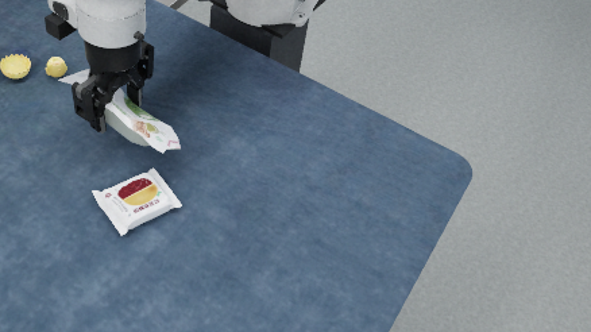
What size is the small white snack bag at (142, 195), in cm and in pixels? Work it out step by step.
Physical size ≈ 9.6 cm
Edge pixels: (106, 213), (165, 184)
Size in pixels = √((165 − 106)² + (213 − 184)²) = 66 px
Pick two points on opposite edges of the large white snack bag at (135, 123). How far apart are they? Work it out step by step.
Physical size ≈ 10.7 cm
Edge pixels: (109, 103), (171, 149)
Size in pixels = √((171 − 109)² + (149 − 103)²) = 77 px
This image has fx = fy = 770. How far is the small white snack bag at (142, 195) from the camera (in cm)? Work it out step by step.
Distance = focal length × physical size ÷ size in pixels = 770 × 9.6 ÷ 66 = 112.0 cm
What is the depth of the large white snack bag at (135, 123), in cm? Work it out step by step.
Distance = focal length × physical size ÷ size in pixels = 770 × 10.7 ÷ 77 = 107.0 cm
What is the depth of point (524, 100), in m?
2.56
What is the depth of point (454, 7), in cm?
288.4
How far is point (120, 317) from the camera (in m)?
0.97
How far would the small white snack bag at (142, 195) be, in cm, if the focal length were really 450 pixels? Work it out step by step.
Distance = focal length × physical size ÷ size in pixels = 450 × 9.6 ÷ 66 = 65.5 cm
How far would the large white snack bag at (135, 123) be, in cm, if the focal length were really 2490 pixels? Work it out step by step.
Distance = focal length × physical size ÷ size in pixels = 2490 × 10.7 ÷ 77 = 346.0 cm
